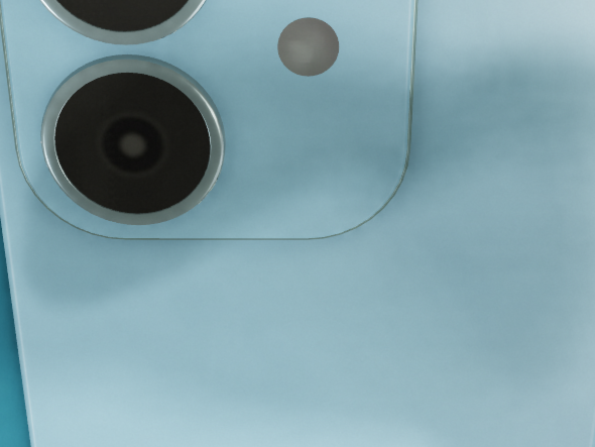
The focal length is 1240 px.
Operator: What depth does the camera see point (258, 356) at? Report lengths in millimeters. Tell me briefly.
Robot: The camera depth at point (258, 356) is 157 mm.
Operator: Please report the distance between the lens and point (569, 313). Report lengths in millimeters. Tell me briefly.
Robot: The z-distance from the camera to point (569, 313) is 154 mm.
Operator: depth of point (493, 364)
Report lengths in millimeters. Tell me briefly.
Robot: Looking through the camera, point (493, 364) is about 157 mm away.
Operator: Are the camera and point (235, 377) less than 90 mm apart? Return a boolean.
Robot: False
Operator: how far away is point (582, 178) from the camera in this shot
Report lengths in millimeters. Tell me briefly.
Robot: The image puts point (582, 178) at a depth of 145 mm.
